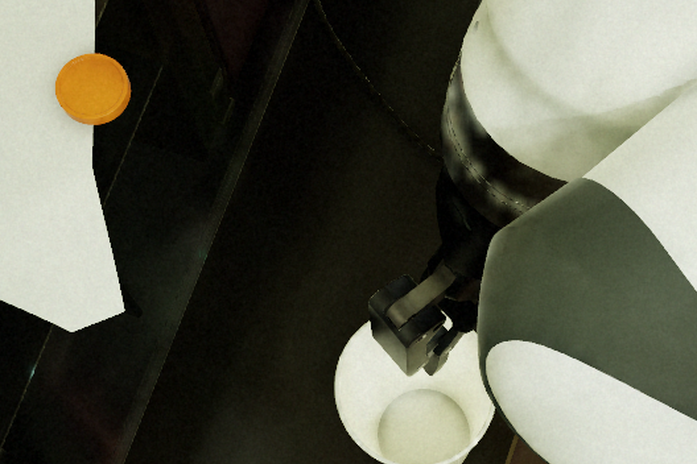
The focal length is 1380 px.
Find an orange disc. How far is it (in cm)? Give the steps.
Pixel: (106, 90)
Edge pixels: (60, 105), (125, 72)
Size in the image = √((125 − 60)² + (105 − 72)²) = 73 px
Physical size ≈ 3.1 cm
Distance = focal length × physical size / size in the image = 1380 × 3.1 / 73 = 58.6 cm
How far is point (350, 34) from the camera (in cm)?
90.3
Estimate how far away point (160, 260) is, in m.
0.858
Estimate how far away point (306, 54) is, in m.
0.899
